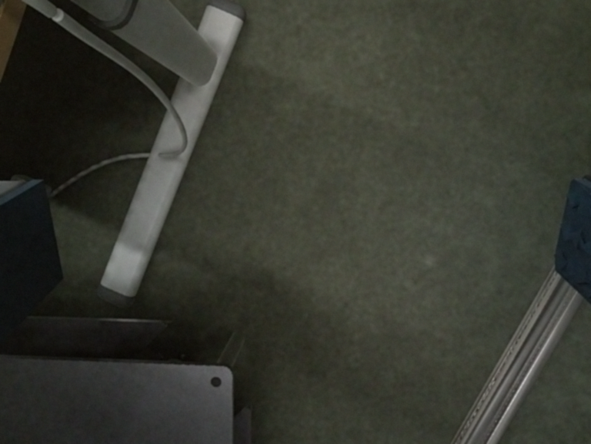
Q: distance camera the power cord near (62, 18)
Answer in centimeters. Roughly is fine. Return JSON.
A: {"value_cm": 28}
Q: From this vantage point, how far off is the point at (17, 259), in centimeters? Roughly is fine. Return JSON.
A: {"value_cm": 8}
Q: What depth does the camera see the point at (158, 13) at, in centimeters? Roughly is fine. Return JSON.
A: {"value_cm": 52}
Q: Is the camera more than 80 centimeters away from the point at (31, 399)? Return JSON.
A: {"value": false}
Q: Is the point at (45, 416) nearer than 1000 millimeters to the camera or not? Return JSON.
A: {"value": true}
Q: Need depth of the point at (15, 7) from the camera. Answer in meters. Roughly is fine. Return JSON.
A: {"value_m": 0.27}
